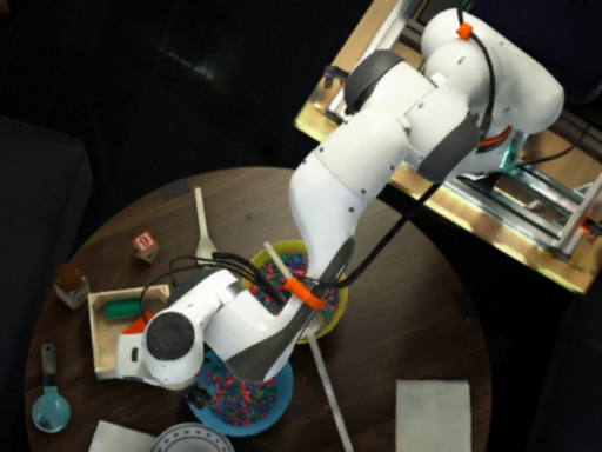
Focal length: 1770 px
(1) Okay, the point at (291, 81) versus the green block near (132, 311): which one's closer to the camera?
Solution: The green block near (132, 311).
(2) Is it the case that the point at (433, 128) is closer to the camera than the white spoon near (207, 247)? (yes/no)
Solution: Yes.
(3) Which one's further back, the point at (105, 357) or the point at (78, 55)?
Solution: The point at (78, 55).
